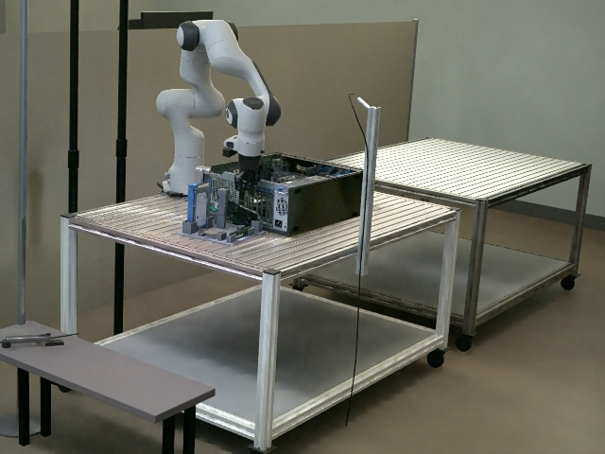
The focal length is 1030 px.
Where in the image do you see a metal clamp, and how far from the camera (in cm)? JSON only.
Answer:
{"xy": [33, 339], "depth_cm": 317.1}

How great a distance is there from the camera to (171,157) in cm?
479.7

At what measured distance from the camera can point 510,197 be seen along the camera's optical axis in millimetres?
4381

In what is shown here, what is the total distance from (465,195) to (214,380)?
1369 mm

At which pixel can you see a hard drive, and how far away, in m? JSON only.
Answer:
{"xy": [198, 213], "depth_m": 3.414}

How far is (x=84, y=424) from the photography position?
3485 millimetres

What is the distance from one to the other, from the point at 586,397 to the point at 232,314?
1424 mm

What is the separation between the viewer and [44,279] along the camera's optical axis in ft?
14.122

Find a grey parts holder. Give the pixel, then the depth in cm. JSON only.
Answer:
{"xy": [230, 240], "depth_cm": 331.2}

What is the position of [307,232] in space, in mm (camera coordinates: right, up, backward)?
(18, -18, -3524)

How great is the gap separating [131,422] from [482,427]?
4.021 feet

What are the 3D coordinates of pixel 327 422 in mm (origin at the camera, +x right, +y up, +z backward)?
(88, -683, -3611)

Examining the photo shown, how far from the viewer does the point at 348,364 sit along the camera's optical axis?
3740 millimetres

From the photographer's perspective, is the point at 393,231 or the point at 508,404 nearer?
the point at 393,231

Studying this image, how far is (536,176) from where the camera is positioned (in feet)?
15.471

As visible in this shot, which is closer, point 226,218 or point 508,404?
point 226,218

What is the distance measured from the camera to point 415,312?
14.548 ft

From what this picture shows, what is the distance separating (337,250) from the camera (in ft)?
11.014

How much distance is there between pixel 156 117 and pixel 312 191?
1.403 meters

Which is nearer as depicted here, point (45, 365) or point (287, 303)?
point (45, 365)
